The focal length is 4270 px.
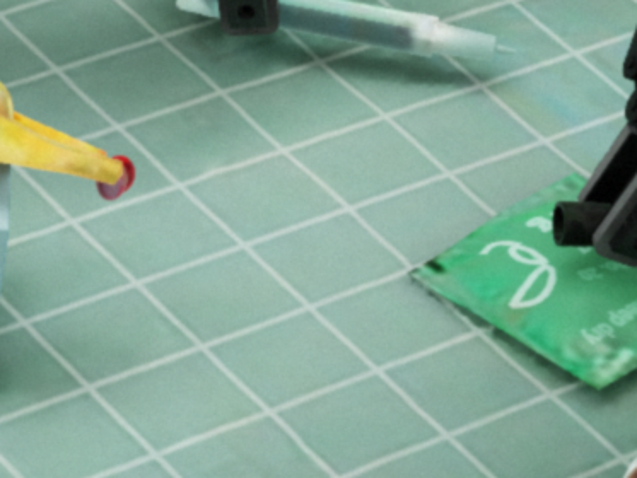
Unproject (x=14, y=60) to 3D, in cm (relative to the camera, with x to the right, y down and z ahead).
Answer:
(-11.3, -6.6, 158.6)

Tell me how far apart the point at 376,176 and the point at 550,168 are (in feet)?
0.224

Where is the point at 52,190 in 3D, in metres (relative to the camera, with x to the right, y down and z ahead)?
(-0.095, -0.017, 1.528)

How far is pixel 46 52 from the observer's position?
1594 mm

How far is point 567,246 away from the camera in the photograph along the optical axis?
1511 millimetres

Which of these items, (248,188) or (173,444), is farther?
(248,188)

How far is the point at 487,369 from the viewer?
58.45 inches

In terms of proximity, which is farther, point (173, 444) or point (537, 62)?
point (537, 62)

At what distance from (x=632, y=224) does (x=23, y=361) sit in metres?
0.219

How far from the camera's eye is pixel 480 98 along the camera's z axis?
1613 millimetres

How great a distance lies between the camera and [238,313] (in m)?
1.488

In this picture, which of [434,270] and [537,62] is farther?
[537,62]

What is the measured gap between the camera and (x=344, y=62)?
1.618 m

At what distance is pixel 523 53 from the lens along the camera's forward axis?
5.382 ft

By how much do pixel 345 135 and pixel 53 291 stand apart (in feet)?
0.500

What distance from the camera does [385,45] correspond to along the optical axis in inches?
63.29

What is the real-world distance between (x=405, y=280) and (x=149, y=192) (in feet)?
0.324
